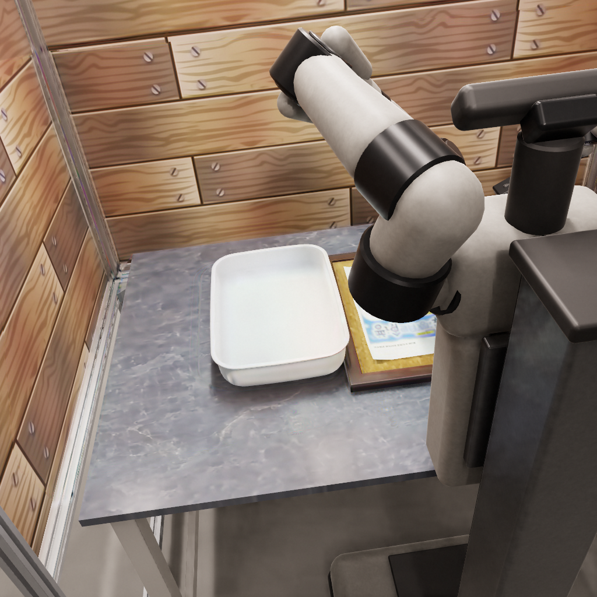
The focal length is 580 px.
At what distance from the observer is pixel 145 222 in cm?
138.9

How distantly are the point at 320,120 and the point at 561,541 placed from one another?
53.9 centimetres

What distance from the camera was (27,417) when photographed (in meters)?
0.922

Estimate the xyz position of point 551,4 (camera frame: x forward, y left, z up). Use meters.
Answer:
(1.182, -0.515, 0.598)

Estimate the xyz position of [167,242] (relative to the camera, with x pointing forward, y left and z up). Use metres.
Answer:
(1.429, 0.322, 0.138)

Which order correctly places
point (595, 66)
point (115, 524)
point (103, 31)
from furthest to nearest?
point (595, 66) → point (103, 31) → point (115, 524)

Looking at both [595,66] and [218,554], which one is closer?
[595,66]

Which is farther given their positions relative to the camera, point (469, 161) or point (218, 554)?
point (218, 554)

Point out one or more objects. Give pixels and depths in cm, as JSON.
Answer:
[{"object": "white tray", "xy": [251, 343], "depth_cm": 113.9}]

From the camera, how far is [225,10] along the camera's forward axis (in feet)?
3.680

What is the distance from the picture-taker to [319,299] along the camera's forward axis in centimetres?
122.6

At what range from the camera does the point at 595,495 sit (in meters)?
0.607

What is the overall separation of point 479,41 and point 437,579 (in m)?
1.174

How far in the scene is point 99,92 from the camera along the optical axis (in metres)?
1.192

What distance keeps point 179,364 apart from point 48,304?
10.34 inches

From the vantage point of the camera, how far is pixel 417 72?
123.7 cm

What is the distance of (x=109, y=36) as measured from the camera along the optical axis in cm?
112.7

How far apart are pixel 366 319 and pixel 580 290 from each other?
681 millimetres
